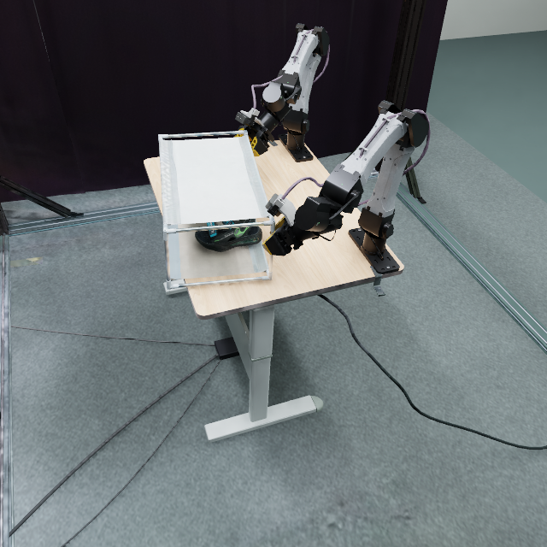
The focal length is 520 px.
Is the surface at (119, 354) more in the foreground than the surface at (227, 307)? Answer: no
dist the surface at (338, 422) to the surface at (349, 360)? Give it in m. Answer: 0.28 meters
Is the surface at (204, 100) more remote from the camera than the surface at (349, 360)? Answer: yes
